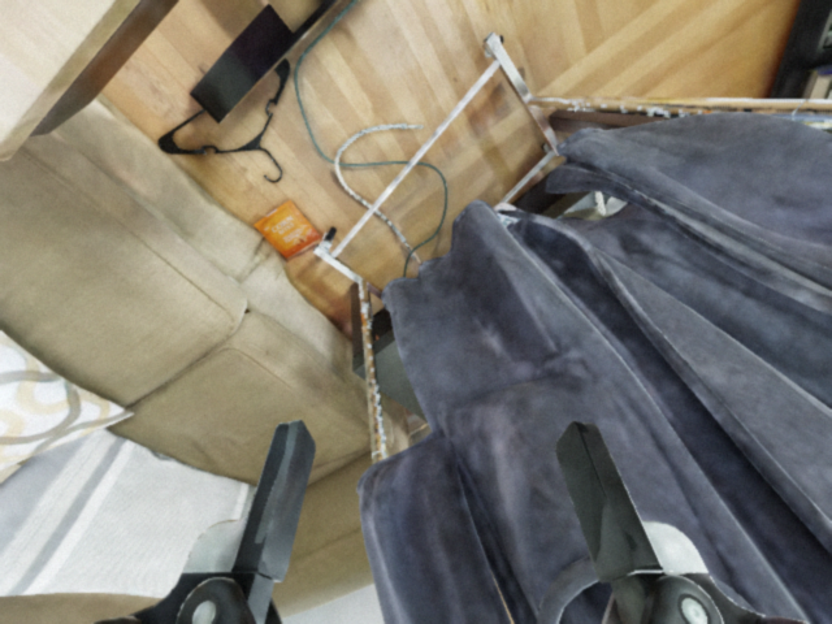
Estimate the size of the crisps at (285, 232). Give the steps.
Actual size ≈ 14.0 cm
Edges: (271, 244), (304, 217)
Apparent size = √((304 - 271)² + (244 - 217)²) = 43 px
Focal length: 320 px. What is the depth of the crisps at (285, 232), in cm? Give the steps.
Depth = focal length × actual size / apparent size = 320 × 14.0 / 43 = 104.2 cm
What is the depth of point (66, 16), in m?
0.219
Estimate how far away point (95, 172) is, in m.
0.568
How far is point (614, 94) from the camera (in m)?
0.988
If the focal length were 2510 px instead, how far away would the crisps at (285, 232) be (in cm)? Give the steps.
Depth = focal length × actual size / apparent size = 2510 × 14.0 / 43 = 817.2 cm
